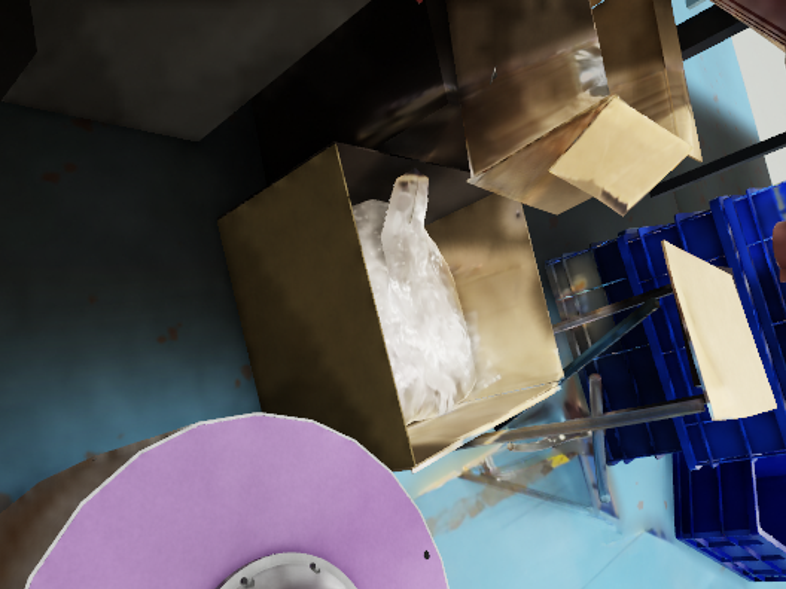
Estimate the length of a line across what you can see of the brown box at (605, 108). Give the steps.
Actual size ≈ 35.5 cm
Edges: (461, 108), (692, 108)
Apparent size = 692 - 461 = 231 px
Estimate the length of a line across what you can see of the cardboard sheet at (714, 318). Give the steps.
Actual size ≈ 29.9 cm
Edges: (695, 257), (745, 416)
Apparent size = sqrt((745 - 695)^2 + (416 - 257)^2) = 167 px
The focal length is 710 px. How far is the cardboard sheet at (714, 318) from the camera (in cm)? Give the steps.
Distance = focal length * actual size / apparent size = 710 * 29.9 / 167 = 127.1 cm
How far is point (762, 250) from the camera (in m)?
1.526
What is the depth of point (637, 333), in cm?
183.0
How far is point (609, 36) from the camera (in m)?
1.144
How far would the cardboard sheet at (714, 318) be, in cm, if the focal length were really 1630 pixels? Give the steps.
Distance = focal length * actual size / apparent size = 1630 * 29.9 / 167 = 291.8 cm
